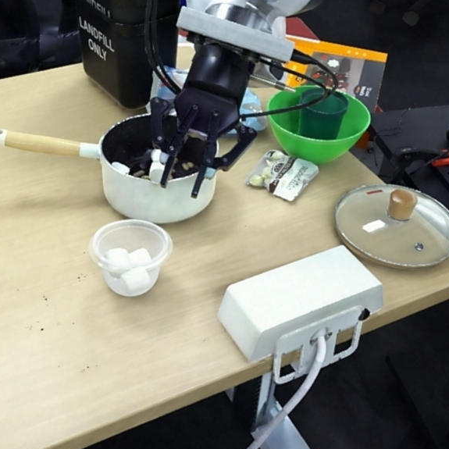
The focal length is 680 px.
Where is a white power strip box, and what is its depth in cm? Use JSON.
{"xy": [333, 290], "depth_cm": 77.4}
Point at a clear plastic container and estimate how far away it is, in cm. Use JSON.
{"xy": [147, 234], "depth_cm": 84.9}
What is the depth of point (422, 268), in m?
0.875
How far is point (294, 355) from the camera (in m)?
0.792
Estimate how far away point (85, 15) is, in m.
1.109
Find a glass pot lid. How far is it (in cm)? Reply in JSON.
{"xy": [408, 244], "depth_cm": 88.9}
